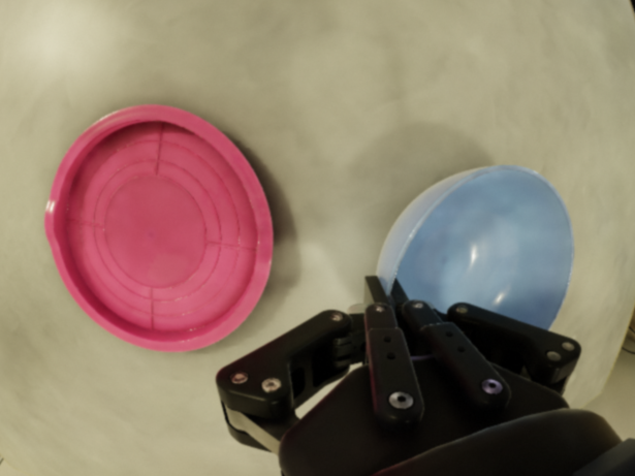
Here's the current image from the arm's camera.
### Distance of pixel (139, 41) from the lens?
The estimated depth of pixel (139, 41) from the camera is 15.9 centimeters.

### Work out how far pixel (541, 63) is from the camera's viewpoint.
The image puts pixel (541, 63) at a depth of 19.4 centimeters.

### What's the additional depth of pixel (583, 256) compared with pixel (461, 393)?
With pixel (461, 393) set to zero depth, pixel (583, 256) sits at 18.4 centimeters.

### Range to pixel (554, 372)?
Relative to the camera, pixel (554, 372) sits at a depth of 7.1 centimeters.

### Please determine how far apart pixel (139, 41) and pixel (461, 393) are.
Between pixel (139, 41) and pixel (461, 393), the distance is 26.1 centimeters.

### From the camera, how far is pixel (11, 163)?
Looking through the camera, pixel (11, 163) is about 16.2 centimeters away.

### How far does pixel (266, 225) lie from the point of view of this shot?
The estimated depth of pixel (266, 225) from the camera is 18.6 centimeters.

